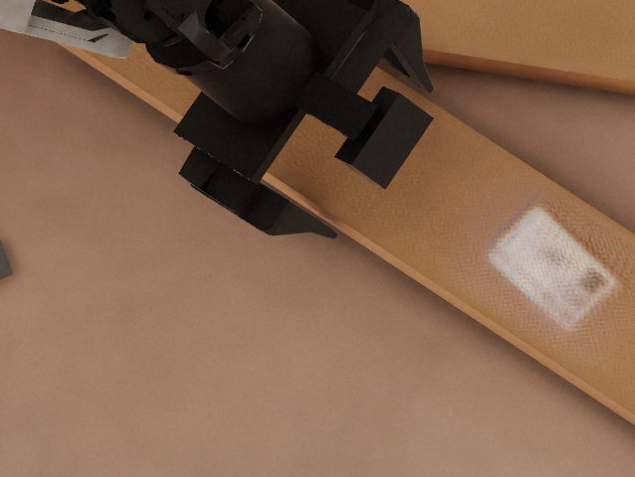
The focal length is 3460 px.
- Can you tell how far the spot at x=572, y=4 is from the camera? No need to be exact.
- Approximately 1.9 metres
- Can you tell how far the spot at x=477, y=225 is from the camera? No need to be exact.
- Approximately 1.8 metres
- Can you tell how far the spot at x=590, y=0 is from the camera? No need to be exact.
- Approximately 1.9 metres
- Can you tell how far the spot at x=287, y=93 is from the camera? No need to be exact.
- Approximately 1.7 metres
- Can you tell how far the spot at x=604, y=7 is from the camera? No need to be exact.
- Approximately 1.9 metres
